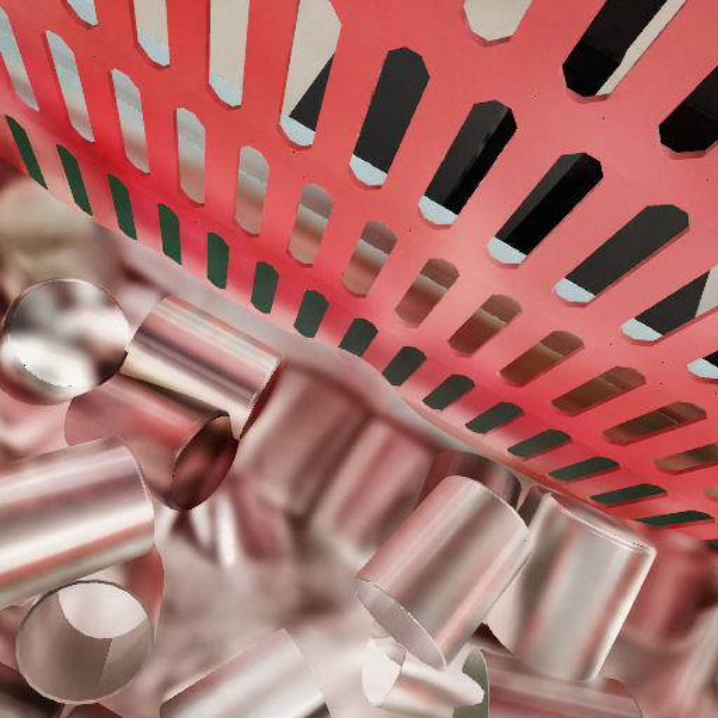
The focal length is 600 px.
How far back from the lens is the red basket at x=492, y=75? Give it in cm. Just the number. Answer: 7.6
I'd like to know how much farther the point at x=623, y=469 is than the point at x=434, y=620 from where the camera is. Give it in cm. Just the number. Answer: 3.2
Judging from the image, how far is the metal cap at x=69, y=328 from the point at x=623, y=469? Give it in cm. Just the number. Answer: 13.2
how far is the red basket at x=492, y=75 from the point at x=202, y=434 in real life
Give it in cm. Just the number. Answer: 9.3
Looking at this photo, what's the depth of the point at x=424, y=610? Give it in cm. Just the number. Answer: 11.4
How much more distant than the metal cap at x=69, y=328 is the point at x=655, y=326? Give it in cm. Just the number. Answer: 66.9
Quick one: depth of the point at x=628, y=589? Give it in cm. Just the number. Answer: 12.3
